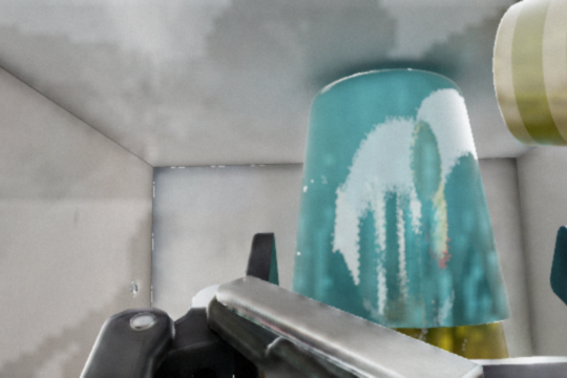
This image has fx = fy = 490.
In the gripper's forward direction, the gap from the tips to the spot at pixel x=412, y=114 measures 0.6 centimetres.
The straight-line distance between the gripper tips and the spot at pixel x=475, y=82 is 6.7 centimetres.
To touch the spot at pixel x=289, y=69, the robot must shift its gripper 3.9 centimetres left, 5.4 centimetres up and 2.1 centimetres forward.
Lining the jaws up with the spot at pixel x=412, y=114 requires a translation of 0.0 centimetres right and 4.1 centimetres up.
